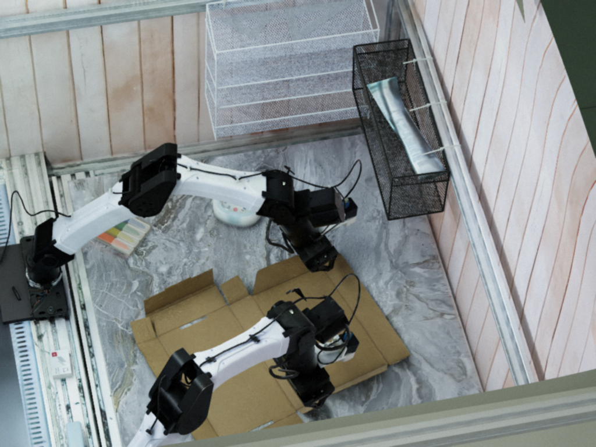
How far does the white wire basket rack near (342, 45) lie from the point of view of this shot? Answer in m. ~4.04 meters
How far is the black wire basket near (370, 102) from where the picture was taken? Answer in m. ~3.96 meters
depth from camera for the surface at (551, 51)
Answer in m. ~3.34 meters
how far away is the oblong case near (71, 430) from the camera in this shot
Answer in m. ~3.93 meters
